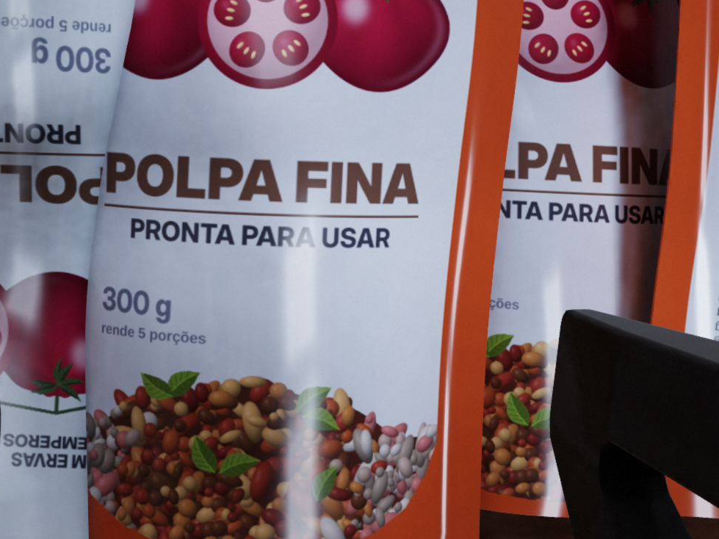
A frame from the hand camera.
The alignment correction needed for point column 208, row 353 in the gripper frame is 11 mm left and 63 mm down.
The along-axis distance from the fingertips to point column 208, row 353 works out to 110 mm.
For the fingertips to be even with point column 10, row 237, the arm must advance 124 mm.
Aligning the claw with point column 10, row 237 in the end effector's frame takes 55 mm left and 41 mm down.
